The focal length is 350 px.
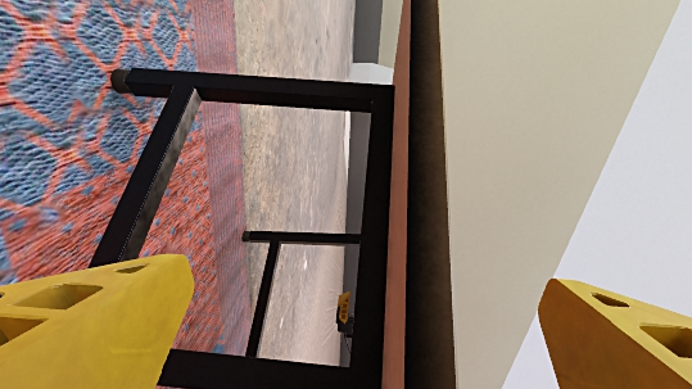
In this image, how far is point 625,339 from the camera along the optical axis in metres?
0.063

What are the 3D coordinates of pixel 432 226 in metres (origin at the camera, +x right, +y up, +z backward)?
(0.038, -0.013, -0.151)

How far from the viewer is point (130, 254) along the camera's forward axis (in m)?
0.272

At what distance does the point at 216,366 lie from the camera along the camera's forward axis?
22.8 centimetres

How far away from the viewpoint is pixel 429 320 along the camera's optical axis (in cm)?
13.5

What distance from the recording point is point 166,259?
9.0 centimetres

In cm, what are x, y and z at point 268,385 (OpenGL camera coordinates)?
(-4.7, -11.7, -22.2)

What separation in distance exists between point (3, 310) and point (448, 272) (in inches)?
5.11

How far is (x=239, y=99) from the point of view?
345mm

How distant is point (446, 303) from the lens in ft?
0.450

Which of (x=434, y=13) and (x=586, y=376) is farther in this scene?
(x=434, y=13)

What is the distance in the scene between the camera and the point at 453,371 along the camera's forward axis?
0.417 ft

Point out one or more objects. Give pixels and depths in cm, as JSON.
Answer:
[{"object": "light wooden table", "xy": [412, 193], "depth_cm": 15.9}]

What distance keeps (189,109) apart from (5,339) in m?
0.299

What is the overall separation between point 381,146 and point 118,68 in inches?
10.96

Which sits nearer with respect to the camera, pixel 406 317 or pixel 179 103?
pixel 406 317

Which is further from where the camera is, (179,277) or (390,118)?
(390,118)

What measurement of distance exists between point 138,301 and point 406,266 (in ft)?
0.316
